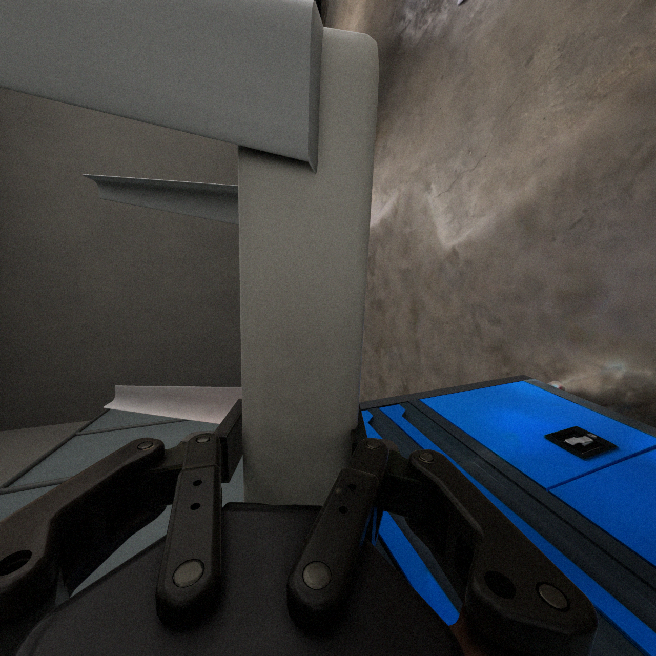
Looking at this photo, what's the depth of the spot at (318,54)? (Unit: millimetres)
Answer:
around 103 millimetres
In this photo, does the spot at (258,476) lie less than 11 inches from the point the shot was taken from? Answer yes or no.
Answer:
yes
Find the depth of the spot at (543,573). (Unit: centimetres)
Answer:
around 6.8 centimetres
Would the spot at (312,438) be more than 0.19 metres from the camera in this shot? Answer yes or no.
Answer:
no
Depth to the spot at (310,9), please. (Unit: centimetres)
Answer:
around 9.9 centimetres
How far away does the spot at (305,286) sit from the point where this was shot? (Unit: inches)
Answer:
around 4.7 inches
